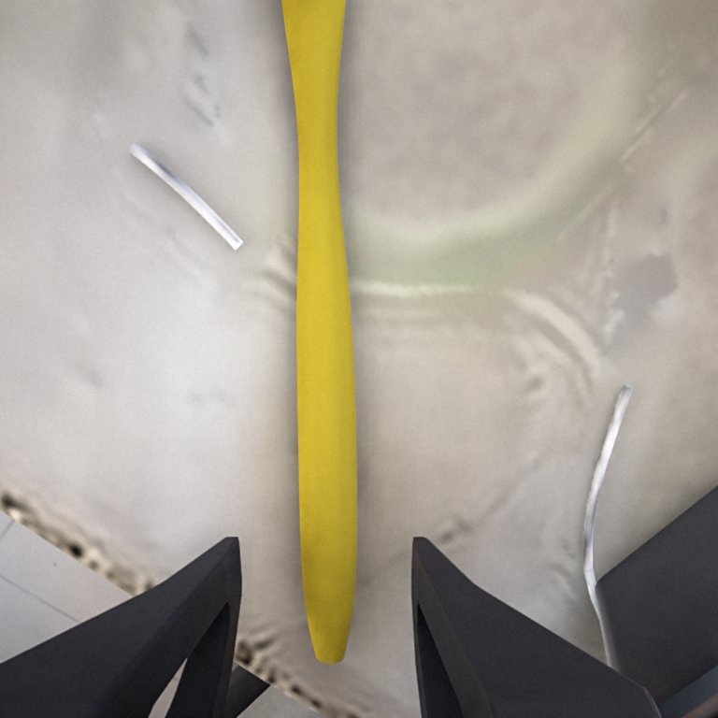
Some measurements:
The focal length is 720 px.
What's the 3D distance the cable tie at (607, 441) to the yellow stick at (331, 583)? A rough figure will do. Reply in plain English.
distance from the cable tie at (607, 441) to the yellow stick at (331, 583) is roughly 7cm
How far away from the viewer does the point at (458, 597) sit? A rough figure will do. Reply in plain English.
The estimated depth of the point at (458, 597) from the camera is 11cm.
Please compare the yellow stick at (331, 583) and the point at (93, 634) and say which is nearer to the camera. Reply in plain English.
In the depth comparison of the yellow stick at (331, 583) and the point at (93, 634), the closer one is the point at (93, 634).
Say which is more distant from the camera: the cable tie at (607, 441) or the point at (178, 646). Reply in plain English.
Between the cable tie at (607, 441) and the point at (178, 646), the one lying at greater depth is the cable tie at (607, 441).
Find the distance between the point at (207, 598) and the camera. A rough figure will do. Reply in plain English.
The distance from the camera to the point at (207, 598) is 13cm.
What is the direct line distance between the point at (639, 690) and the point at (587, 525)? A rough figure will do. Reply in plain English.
Between the point at (639, 690) and the point at (587, 525), the distance is 8cm.
